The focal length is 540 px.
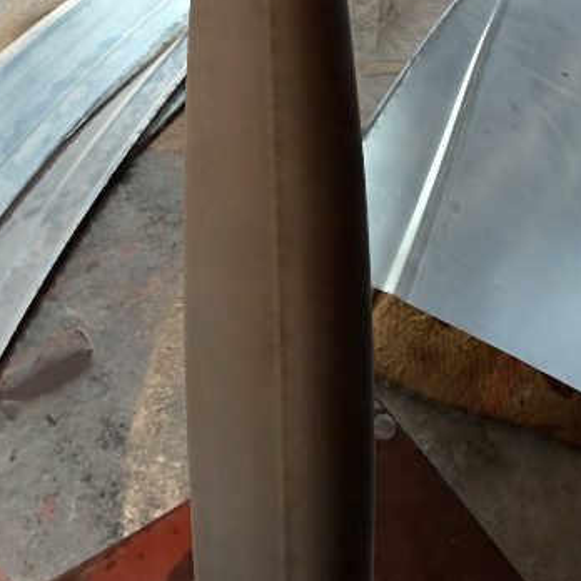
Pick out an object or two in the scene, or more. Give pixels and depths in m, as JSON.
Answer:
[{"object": "large metal panel", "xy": [530, 226], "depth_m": 0.236}, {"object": "club hammer", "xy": [311, 287], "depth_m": 0.087}]

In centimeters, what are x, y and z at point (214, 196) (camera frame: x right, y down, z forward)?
(-1.3, -1.6, 9.1)

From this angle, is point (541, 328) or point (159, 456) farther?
point (159, 456)

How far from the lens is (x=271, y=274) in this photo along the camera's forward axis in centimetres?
8.7

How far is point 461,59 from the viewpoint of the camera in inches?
14.73

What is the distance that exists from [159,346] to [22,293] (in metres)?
0.175

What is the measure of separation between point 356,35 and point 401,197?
0.689 meters

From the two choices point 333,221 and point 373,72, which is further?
point 373,72

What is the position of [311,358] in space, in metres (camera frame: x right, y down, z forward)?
(0.003, 0.011, 0.085)

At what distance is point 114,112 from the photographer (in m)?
0.691

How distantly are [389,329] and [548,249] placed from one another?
0.972ft

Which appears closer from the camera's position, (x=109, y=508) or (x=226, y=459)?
(x=226, y=459)

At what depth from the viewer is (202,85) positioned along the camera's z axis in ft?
0.318

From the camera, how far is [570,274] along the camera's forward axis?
21.9 centimetres

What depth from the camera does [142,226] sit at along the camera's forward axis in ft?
2.004

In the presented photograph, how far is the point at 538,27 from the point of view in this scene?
49.2cm

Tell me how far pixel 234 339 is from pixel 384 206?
0.151m

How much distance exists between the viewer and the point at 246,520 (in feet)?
0.266
